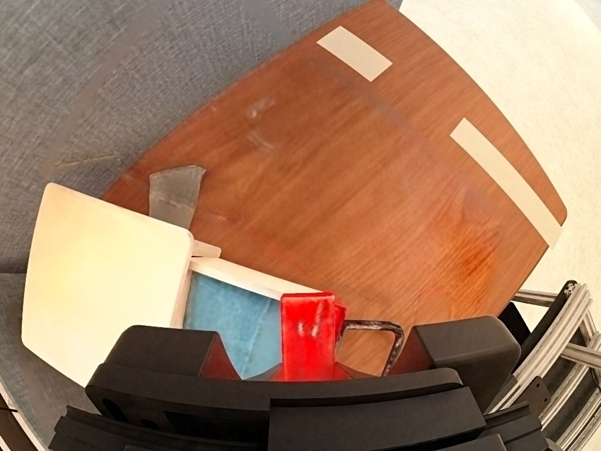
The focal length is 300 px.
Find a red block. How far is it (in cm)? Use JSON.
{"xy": [298, 309], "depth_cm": 14.3}
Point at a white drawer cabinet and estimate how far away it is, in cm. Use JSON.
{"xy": [103, 273], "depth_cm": 17.2}
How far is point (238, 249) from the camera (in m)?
0.28
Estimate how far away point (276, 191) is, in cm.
28.0
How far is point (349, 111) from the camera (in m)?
0.29
